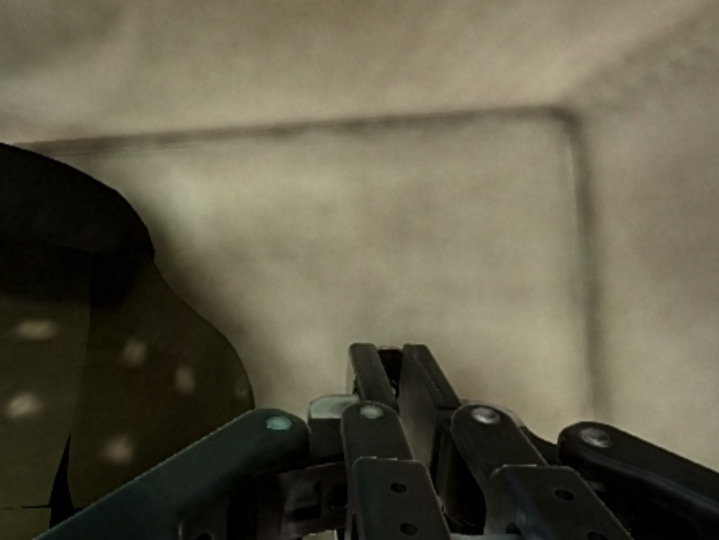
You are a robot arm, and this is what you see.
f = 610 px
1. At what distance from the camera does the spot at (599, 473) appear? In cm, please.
About 11.8 cm.
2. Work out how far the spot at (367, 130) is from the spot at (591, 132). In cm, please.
Just about 7.1 cm.
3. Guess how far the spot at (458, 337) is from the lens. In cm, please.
21.6 cm from the camera.
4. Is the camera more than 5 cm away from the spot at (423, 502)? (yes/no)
Yes
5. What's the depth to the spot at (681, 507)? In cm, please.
The depth is 11.1 cm.
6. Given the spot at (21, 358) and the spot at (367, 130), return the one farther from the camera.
The spot at (367, 130) is more distant.
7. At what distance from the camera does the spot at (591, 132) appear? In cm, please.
Roughly 21.6 cm from the viewpoint.
